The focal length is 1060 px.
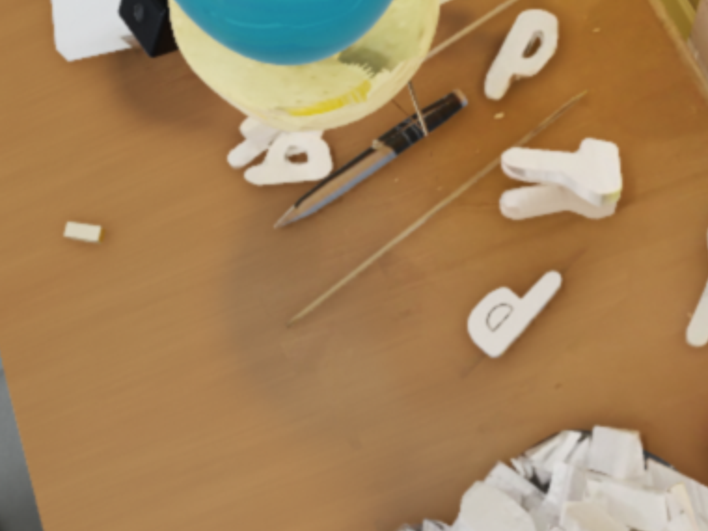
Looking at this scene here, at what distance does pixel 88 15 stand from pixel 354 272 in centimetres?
26.6

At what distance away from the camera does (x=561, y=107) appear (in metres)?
0.68

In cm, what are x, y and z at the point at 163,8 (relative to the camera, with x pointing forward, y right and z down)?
(58.9, -10.8, -14.6)

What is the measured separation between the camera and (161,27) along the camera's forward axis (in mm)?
598

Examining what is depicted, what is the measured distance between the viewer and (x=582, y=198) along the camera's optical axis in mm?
642

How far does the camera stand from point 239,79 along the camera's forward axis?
1.222ft

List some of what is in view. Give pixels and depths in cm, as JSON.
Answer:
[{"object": "black pen", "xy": [405, 138], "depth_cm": 67.5}]

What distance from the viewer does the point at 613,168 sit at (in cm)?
62.1

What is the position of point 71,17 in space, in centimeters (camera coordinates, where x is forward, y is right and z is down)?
(72.9, -20.0, -17.6)

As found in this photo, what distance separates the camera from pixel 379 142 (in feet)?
2.21

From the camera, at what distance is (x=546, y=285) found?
0.65m

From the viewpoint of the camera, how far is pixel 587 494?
0.61 meters
